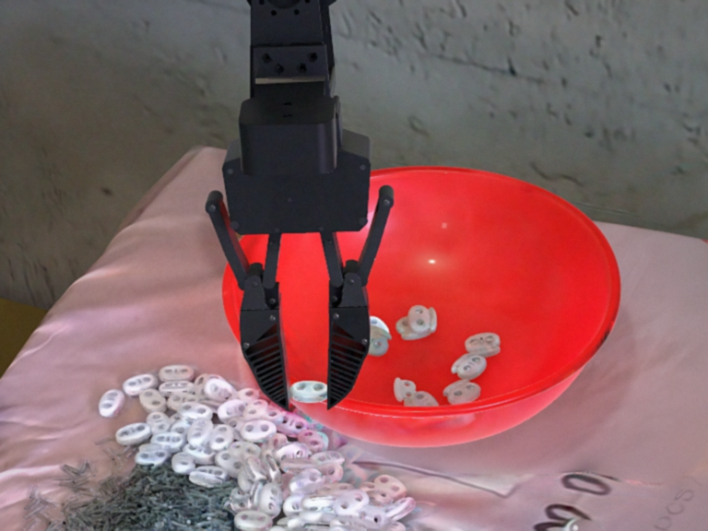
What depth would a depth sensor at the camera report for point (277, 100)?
4 feet.
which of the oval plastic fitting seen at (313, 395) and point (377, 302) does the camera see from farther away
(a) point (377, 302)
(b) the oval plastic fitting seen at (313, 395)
(a) point (377, 302)
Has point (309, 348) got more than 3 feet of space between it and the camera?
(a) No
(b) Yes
(b) Yes
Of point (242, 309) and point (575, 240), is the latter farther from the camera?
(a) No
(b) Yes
(b) Yes
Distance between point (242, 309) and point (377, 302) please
1 foot.
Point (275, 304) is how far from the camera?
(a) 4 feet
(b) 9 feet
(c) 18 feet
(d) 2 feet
(a) 4 feet
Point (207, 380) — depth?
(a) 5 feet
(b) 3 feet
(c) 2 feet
(a) 5 feet
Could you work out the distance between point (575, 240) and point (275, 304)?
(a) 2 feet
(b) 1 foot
(b) 1 foot
